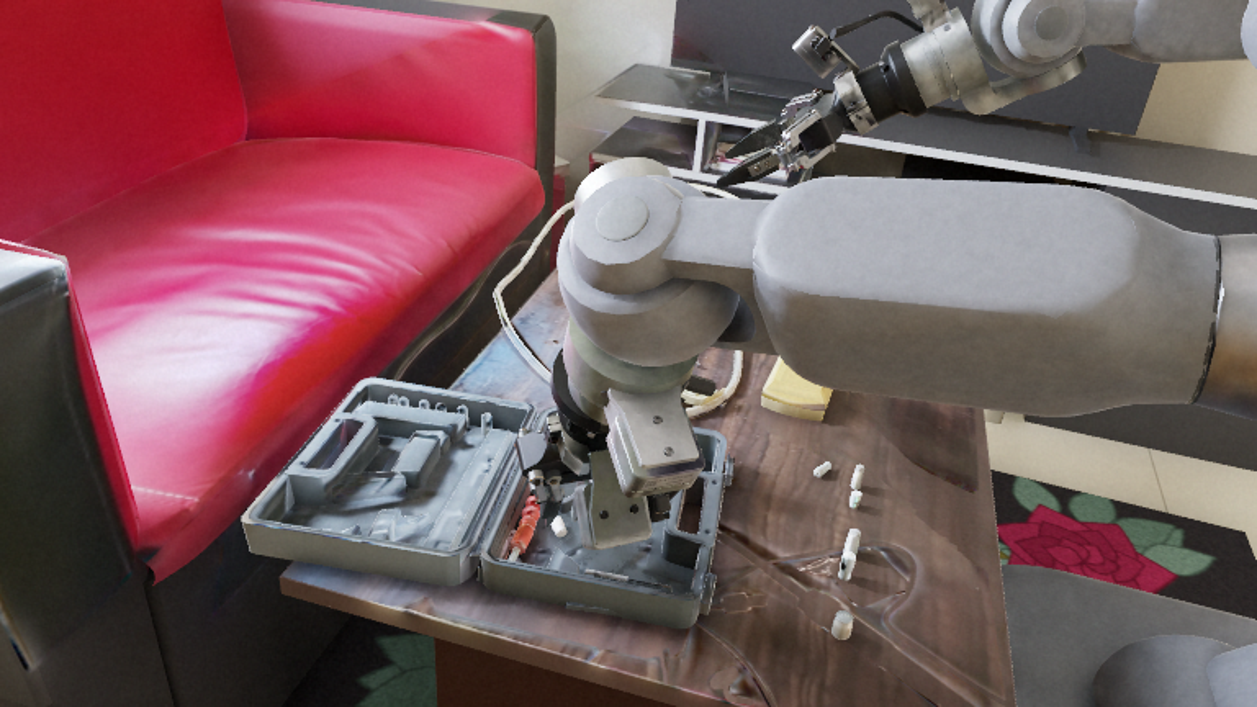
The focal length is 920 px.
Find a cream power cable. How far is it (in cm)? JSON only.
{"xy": [500, 300], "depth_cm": 105.0}
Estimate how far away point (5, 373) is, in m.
0.64
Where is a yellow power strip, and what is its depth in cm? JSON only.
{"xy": [768, 396], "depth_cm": 90.1}
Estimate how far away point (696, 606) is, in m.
0.64
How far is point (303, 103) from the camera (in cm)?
171.5
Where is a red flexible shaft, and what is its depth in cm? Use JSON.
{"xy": [516, 549], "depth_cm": 69.1}
